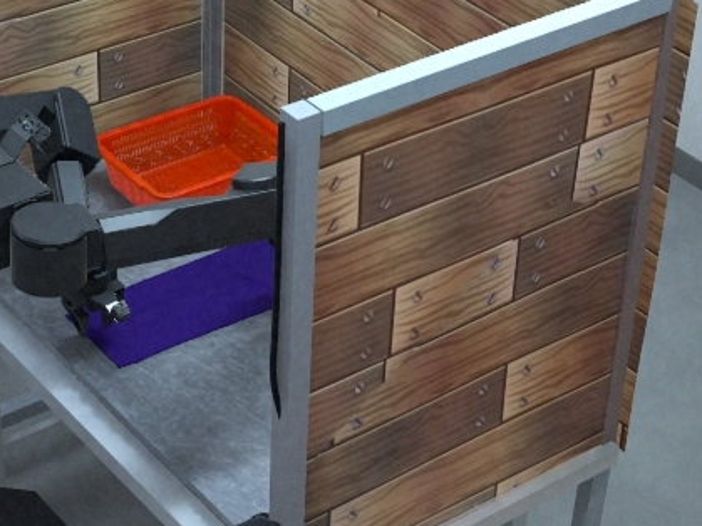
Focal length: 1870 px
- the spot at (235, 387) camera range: 3.38 meters
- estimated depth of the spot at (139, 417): 3.30 meters
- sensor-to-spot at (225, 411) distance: 3.33 meters
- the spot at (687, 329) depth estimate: 4.87 meters
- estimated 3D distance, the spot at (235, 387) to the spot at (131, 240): 0.51 meters
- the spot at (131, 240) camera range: 2.97 meters
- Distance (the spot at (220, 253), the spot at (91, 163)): 0.38 meters
